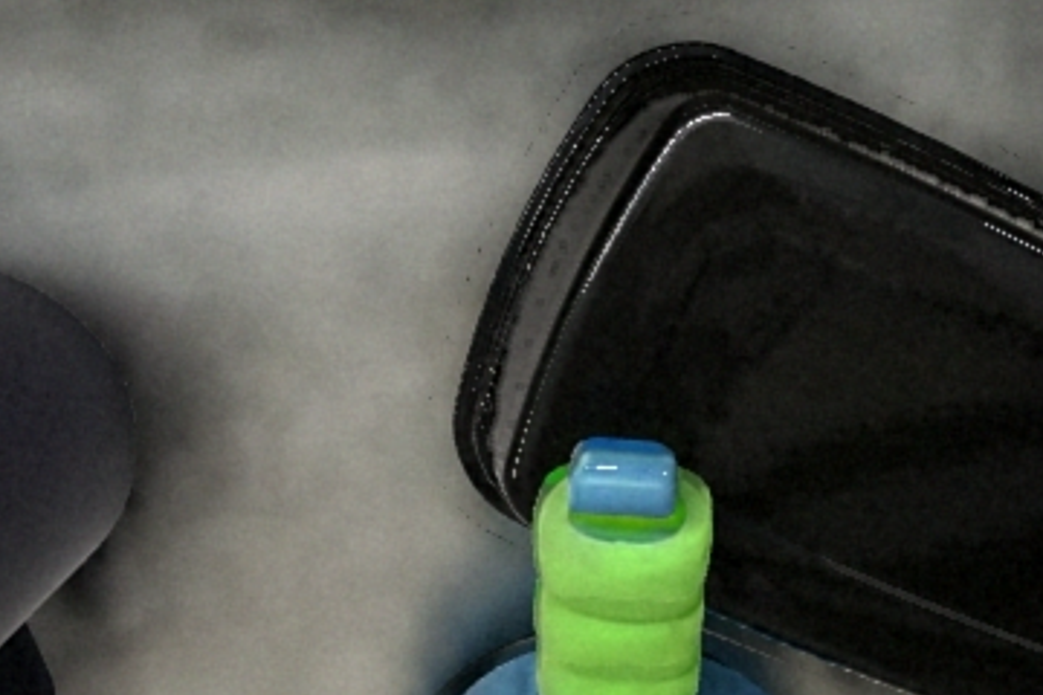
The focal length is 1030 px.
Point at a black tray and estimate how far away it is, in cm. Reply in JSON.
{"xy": [977, 360], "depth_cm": 23.6}
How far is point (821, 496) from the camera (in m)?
0.24
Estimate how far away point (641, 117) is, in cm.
23.8
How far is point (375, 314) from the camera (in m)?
0.27
